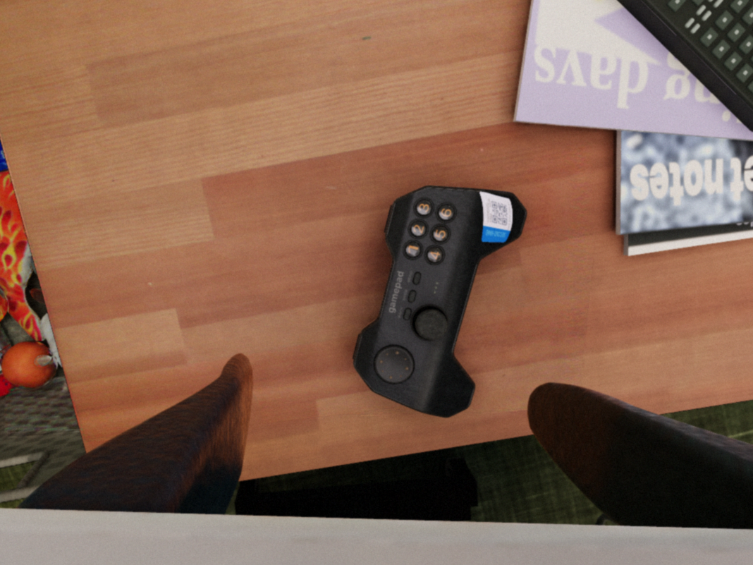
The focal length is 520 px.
Prompt: Work out how far left or right the spot at pixel (299,6) is from the claw. Give it in inches.
Response: left: 1.2 inches

Prompt: how far left-right is the spot at pixel (556,352) relative to the hand
Give it in inches.
Response: right: 6.2 inches

Prompt: how far till the fingertips are even with the black gamepad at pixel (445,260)
Give it in inches.
Response: 6.9 inches

Prompt: I need the distance from the fingertips to the magazine at (560,70). Give it in inches.
Response: 11.1 inches

